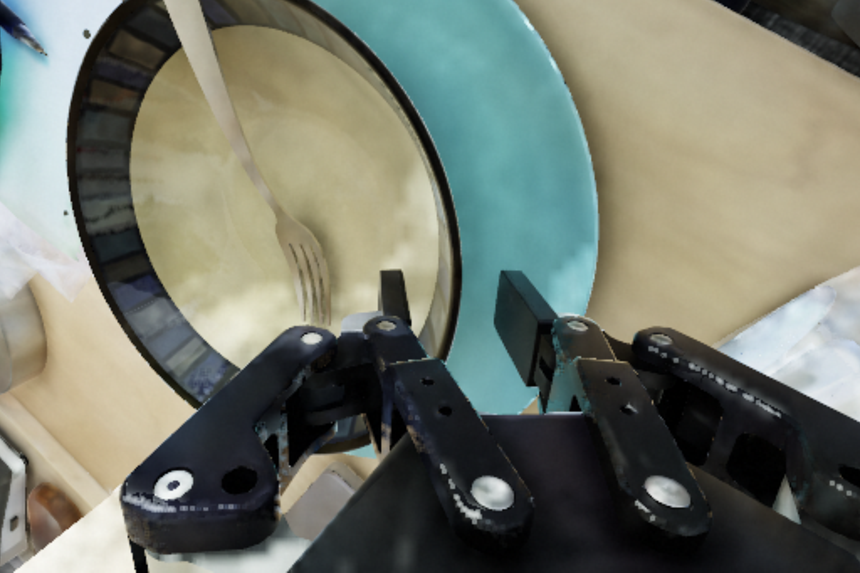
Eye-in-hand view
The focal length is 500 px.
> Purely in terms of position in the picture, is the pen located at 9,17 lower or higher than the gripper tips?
Higher
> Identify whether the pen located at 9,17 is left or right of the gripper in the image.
Left
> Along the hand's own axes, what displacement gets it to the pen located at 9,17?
9.1 in left, 3.8 in up and 7.0 in forward
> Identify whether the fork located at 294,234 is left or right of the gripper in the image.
Left
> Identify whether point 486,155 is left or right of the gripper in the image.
Right
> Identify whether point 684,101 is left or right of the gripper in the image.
Right
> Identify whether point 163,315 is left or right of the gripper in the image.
Left
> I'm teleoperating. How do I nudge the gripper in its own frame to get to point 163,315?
5.3 in left, 2.1 in down and 3.5 in forward
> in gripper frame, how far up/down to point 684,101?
2.4 in up
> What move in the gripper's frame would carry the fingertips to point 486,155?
0.9 in right, 1.5 in up and 2.1 in forward
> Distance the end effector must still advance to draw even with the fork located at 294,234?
3.0 in
